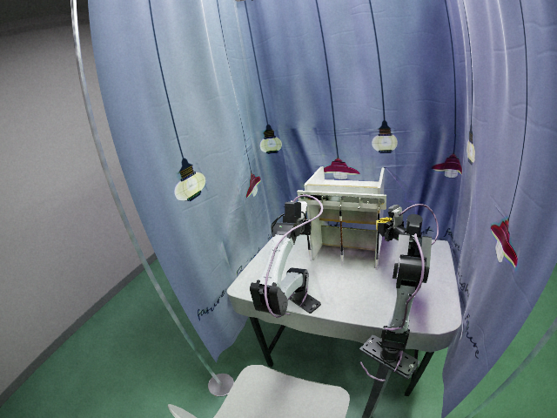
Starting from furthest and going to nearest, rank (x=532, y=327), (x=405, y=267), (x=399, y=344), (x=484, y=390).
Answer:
(x=532, y=327), (x=484, y=390), (x=399, y=344), (x=405, y=267)

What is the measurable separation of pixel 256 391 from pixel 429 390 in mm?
1036

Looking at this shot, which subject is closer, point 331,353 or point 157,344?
point 331,353

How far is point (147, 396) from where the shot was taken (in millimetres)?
1283

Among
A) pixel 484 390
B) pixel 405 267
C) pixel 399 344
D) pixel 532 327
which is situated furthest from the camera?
pixel 532 327

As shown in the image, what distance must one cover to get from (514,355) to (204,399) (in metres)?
2.083

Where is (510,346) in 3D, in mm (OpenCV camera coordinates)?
(1598, 944, 1087)

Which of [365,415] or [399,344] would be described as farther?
[365,415]

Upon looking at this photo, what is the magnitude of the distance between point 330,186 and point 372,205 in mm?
193

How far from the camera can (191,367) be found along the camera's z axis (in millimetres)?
1521

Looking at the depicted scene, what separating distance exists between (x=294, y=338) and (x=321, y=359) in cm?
26.4

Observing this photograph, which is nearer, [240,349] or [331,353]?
[331,353]

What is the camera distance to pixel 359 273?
44.53 inches

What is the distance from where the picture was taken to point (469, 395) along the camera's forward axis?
940 millimetres

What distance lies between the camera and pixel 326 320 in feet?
3.093

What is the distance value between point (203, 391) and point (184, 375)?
20.3cm

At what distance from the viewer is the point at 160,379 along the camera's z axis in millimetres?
1422

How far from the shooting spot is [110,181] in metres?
0.757

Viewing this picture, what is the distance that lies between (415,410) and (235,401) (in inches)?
39.68

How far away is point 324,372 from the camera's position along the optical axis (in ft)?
4.547

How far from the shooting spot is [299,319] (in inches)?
39.66

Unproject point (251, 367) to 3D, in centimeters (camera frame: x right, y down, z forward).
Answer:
(-12.8, 74.0, 104.6)

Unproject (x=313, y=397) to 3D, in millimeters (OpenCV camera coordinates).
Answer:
(147, 785, 873)
